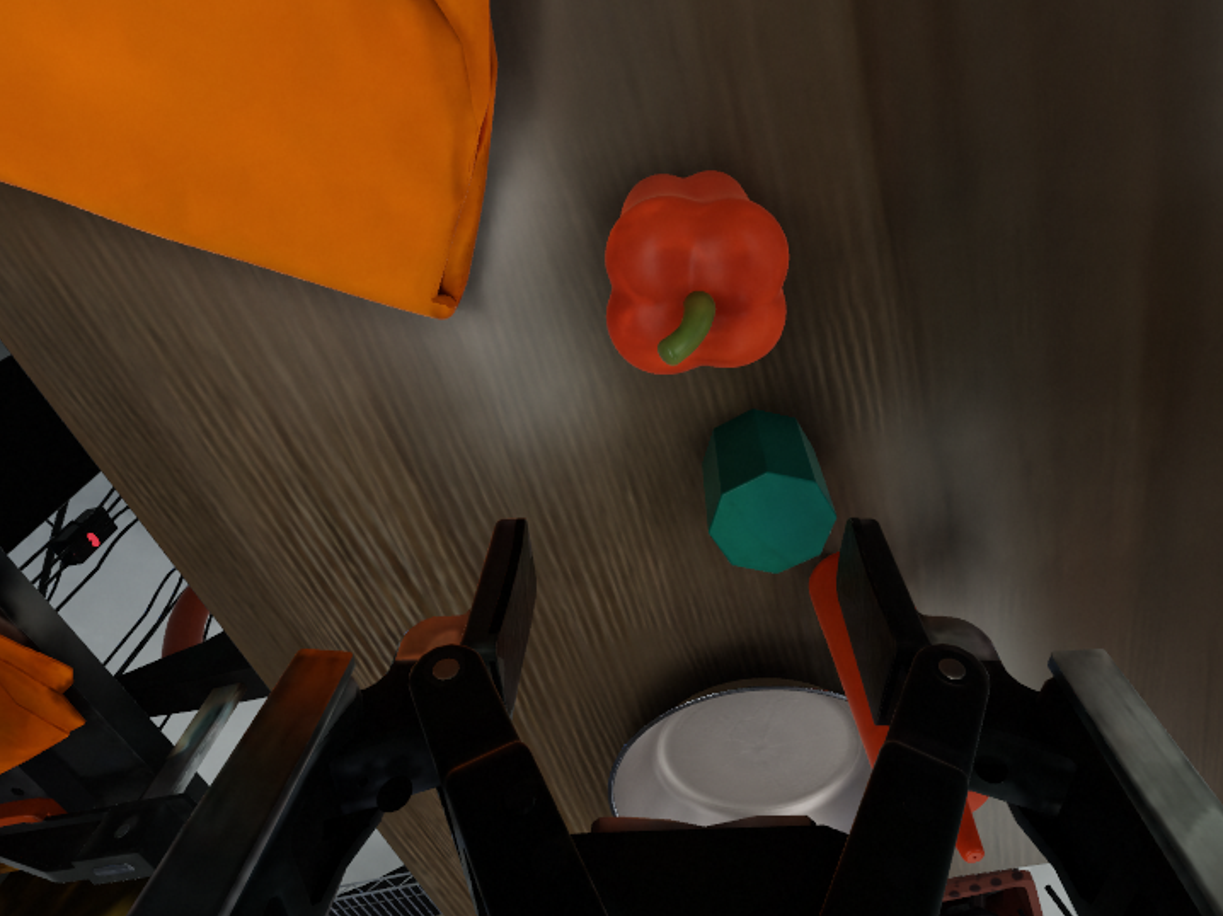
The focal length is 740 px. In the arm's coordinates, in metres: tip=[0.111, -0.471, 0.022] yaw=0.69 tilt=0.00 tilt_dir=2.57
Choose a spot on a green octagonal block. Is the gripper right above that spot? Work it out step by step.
Green octagonal block: pixel (786, 520)
Going straight down, the gripper lands at: (678, 363)
Offset right in the picture ≈ 0.032 m
Offset up in the picture ≈ -0.035 m
Picture right, in the arm's axes = (cos(yaw), sin(yaw)) = (cos(0.69), sin(0.69)) = (0.771, 0.637)
Picture up, in the arm's axes = (-sin(yaw), cos(yaw)) = (-0.637, 0.771)
Move = offset right × picture right + offset up × picture up = 0.032 × (0.771, 0.637) + (-0.035) × (-0.637, 0.771) = (0.047, -0.007) m
Target = tip + move = (0.111, -0.471) + (0.047, -0.007) = (0.158, -0.478) m
Distance to move = √(0.047² + (-0.007)²) = 0.048 m
Lined up (within 0.02 m)? 0.048 ≥ 0.02, so no
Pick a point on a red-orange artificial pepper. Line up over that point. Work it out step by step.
Red-orange artificial pepper: pixel (678, 319)
Going straight down, the gripper lands at: (678, 363)
Offset right in the picture ≈ -0.002 m
Offset up in the picture ≈ 0.038 m
Picture right, in the arm's axes = (cos(yaw), sin(yaw)) = (cos(0.69), sin(0.69)) = (0.771, 0.637)
Picture up, in the arm's axes = (-sin(yaw), cos(yaw)) = (-0.637, 0.771)
Move = offset right × picture right + offset up × picture up = -0.002 × (0.771, 0.637) + 0.038 × (-0.637, 0.771) = (-0.026, 0.028) m
Target = tip + move = (0.111, -0.471) + (-0.026, 0.028) = (0.085, -0.443) m
Distance to move = √((-0.026)² + 0.028²) = 0.038 m
Lined up to begin with (within 0.02 m)? 0.038 ≥ 0.02, so no
